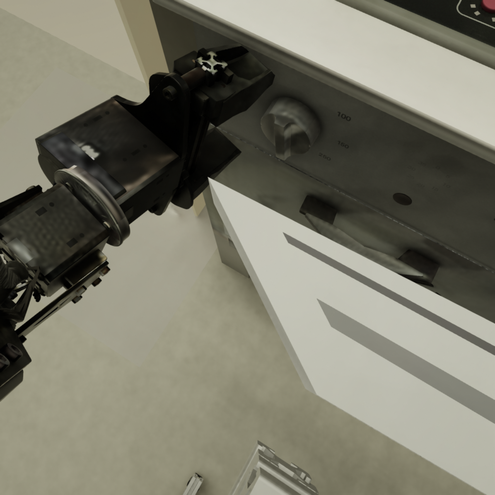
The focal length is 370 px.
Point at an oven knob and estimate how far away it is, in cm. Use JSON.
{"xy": [298, 120], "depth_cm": 23.3}
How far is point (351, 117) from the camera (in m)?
0.22
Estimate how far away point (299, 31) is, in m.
0.20
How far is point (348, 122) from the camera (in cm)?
22.9
